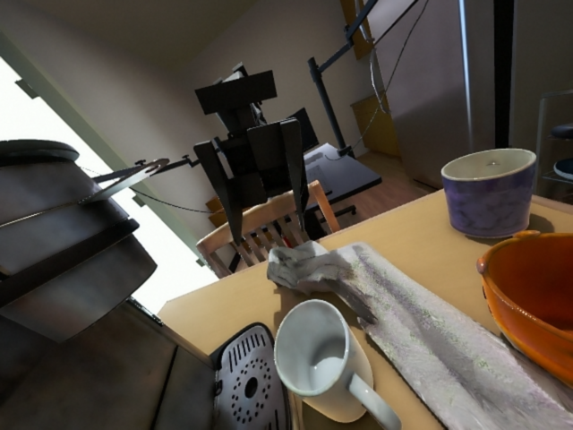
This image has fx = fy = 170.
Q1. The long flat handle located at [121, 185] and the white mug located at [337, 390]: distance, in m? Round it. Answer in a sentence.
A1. A straight line from the long flat handle located at [121, 185] to the white mug located at [337, 390] would be 0.22 metres long.

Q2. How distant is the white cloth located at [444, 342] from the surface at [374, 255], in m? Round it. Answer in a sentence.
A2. The vector from the surface at [374, 255] to the white cloth located at [444, 342] has a length of 0.10 metres.

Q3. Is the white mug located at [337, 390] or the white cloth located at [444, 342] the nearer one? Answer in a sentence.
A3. Of the white mug located at [337, 390] and the white cloth located at [444, 342], the shallower in depth is the white mug.

